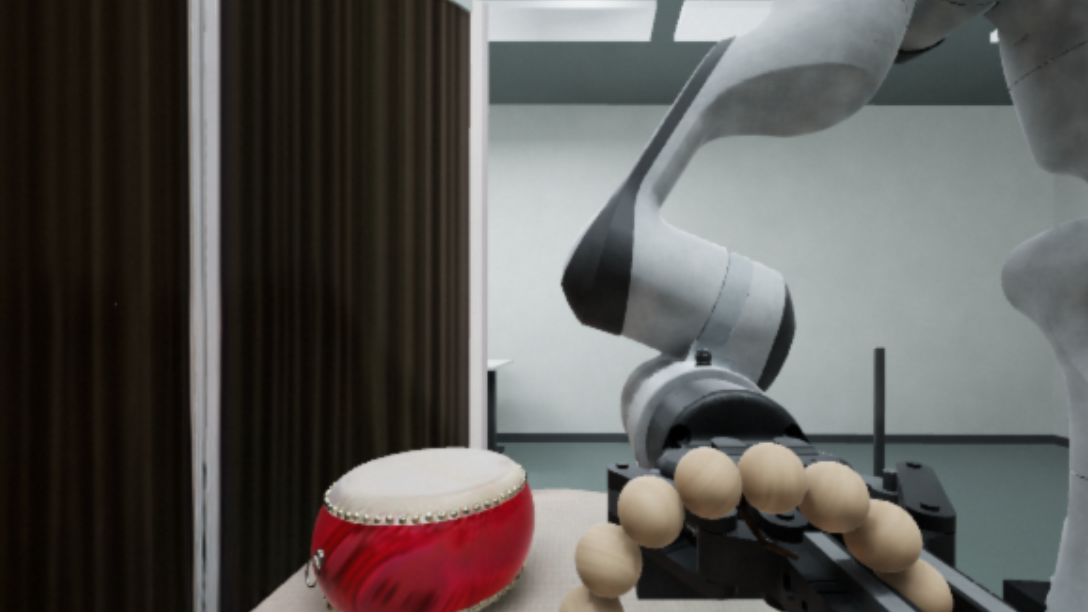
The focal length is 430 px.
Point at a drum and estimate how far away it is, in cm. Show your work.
Position in the image: (445, 550)
Edge pixels: (312, 539), (532, 539)
Apparent size = 532 - 312 = 220 px
Actual size ≈ 21.5 cm
Distance = focal length * actual size / apparent size = 430 * 21.5 / 220 = 42.0 cm
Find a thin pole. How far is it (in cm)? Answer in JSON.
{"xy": [880, 409], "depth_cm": 100.6}
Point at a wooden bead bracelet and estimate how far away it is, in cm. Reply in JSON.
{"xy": [834, 511], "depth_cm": 8.9}
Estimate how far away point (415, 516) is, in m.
0.40
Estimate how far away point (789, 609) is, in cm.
11.1
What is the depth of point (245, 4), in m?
0.71
